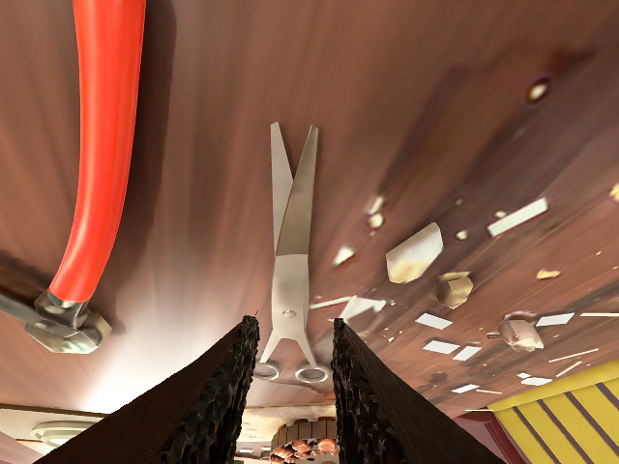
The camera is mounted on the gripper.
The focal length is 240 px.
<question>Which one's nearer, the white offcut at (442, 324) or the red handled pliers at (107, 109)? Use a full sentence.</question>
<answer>Measured from the camera, the closer of the white offcut at (442, 324) and the red handled pliers at (107, 109) is the red handled pliers.</answer>
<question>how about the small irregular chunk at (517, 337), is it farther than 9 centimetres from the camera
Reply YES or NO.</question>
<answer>YES</answer>
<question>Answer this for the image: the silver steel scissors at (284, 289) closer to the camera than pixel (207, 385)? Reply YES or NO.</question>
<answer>NO</answer>
